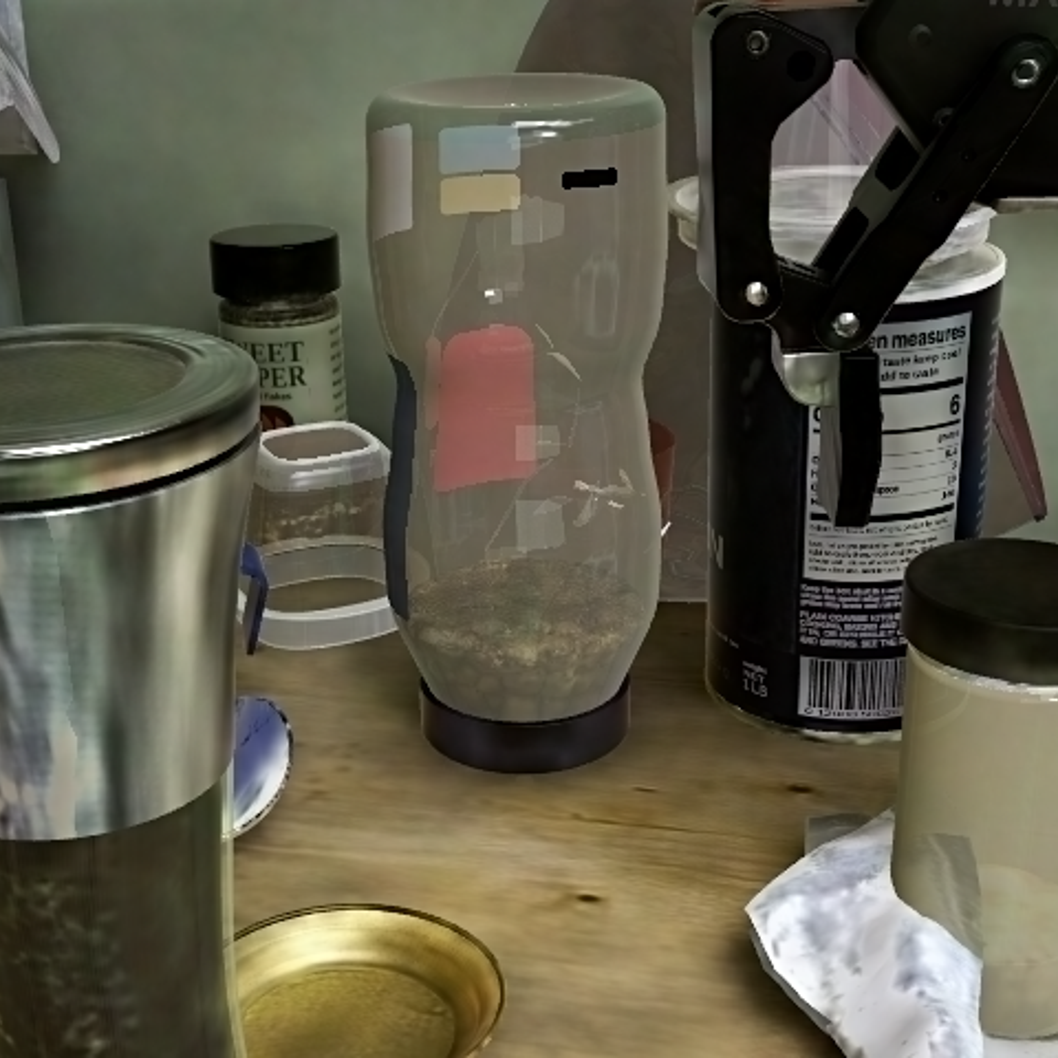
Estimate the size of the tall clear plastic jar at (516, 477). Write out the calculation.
Physical size ≈ 18.3 cm
Endpoints: (516, 73), (516, 720)
Size in the image = 720 - 73 = 647 px
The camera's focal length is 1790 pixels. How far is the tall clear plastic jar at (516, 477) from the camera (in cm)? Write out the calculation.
Depth = focal length · physical size / size in the image = 1790 · 18.3 / 647 = 50.6 cm
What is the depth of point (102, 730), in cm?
24.3
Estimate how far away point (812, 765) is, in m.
0.527
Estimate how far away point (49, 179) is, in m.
0.739
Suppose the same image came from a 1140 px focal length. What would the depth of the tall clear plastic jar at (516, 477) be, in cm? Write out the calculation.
Depth = focal length · physical size / size in the image = 1140 · 18.3 / 647 = 32.2 cm
